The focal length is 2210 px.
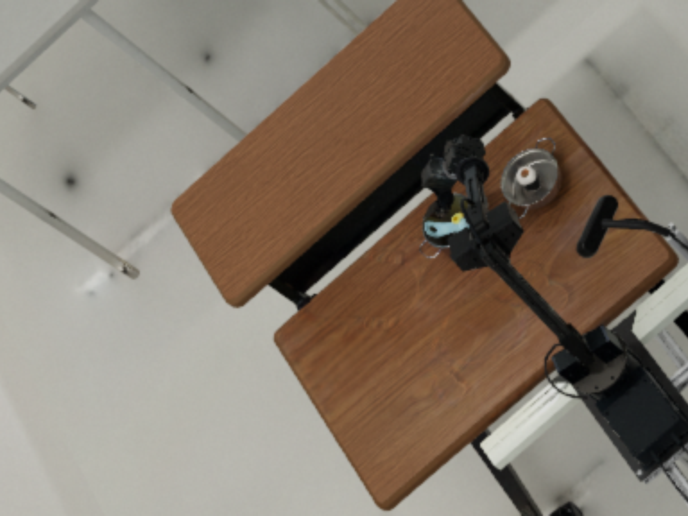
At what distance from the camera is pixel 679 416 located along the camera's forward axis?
10.406 feet

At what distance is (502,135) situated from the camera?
3636 mm

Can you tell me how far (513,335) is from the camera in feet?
11.39

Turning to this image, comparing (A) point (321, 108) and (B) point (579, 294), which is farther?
(A) point (321, 108)

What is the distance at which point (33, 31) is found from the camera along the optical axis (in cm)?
418.4

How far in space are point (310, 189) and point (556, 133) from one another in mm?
411

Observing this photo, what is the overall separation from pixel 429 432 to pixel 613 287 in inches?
14.58

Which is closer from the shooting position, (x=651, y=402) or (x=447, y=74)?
(x=651, y=402)

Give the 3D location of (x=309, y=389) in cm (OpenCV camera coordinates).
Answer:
(-5.7, 21.6, 363.5)

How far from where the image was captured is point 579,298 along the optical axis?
3.44 m

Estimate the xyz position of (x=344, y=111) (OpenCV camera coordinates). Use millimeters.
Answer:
(1, -242, 3660)

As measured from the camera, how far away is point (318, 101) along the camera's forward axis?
370.0 cm

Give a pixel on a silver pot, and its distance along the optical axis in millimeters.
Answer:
[545, 158], 3562 millimeters

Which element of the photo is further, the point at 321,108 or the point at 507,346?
the point at 321,108

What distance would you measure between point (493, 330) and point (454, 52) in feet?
1.51

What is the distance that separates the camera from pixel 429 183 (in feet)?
11.14

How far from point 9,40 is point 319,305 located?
3.048 feet

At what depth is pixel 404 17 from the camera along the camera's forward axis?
367.5 cm
